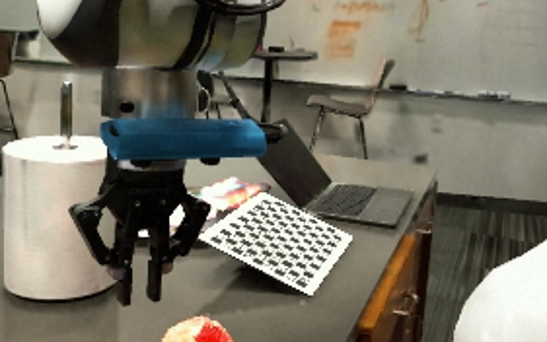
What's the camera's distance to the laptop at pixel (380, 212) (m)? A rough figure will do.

The laptop at pixel (380, 212) sits about 1.54m away.

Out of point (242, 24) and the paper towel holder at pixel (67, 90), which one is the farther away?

The paper towel holder at pixel (67, 90) is more distant.

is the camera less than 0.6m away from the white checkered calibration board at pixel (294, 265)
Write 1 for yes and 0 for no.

0

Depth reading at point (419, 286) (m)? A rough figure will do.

The camera is 2.16m from point (419, 286).

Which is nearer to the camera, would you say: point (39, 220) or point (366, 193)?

Point (39, 220) is closest.

